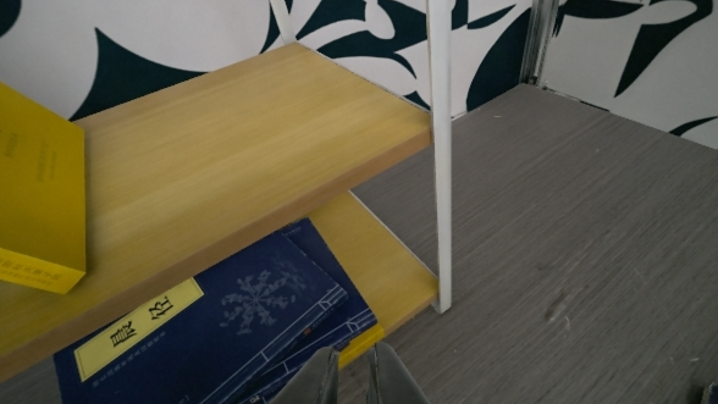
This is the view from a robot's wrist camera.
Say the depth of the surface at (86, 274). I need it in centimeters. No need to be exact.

approximately 15 centimeters

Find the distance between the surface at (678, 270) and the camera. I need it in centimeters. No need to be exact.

approximately 32 centimeters

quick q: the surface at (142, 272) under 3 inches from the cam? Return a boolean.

false

